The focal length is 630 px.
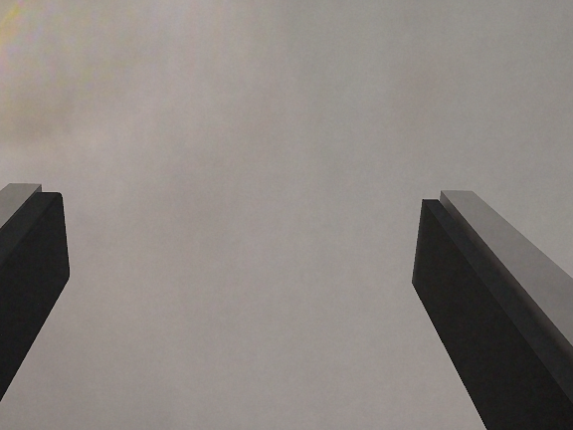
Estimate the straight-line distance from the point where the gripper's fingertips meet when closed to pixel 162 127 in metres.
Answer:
0.16

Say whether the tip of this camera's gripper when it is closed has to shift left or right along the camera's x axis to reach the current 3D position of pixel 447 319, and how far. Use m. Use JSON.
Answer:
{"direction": "right", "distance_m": 0.024}

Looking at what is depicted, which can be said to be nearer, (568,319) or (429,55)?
(568,319)

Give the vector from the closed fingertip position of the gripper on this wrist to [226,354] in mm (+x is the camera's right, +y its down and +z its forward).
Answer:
(-19, 55, 178)

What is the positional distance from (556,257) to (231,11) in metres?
0.15

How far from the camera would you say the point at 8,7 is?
0.22m

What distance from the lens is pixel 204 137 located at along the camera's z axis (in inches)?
9.17

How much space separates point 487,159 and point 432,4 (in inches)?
2.26

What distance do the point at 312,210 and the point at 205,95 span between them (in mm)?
58

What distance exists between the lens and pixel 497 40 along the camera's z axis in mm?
216

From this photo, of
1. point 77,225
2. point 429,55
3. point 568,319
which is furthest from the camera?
point 77,225

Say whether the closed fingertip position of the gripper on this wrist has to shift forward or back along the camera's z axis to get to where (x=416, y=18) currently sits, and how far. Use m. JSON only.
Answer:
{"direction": "forward", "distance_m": 0.132}

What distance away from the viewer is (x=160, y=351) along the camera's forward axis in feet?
0.86

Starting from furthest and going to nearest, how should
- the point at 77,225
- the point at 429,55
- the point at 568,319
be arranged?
the point at 77,225 → the point at 429,55 → the point at 568,319

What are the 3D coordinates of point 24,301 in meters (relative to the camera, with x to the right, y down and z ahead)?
(-0.028, 0.009, 0.066)

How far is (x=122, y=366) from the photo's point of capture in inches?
10.49

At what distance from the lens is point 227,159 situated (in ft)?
0.77

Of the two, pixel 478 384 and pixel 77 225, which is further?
pixel 77 225

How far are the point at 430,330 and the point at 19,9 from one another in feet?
0.64

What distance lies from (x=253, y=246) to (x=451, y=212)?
0.17m

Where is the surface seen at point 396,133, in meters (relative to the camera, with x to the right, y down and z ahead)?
(0.039, -0.029, 0.228)

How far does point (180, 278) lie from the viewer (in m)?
0.25

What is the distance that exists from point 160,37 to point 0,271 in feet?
0.58

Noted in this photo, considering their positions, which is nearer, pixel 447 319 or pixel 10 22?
pixel 447 319

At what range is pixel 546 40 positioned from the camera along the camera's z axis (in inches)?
8.47

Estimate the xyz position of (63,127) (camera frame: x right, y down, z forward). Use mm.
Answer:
(-85, -33, 235)

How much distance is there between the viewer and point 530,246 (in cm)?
6.8
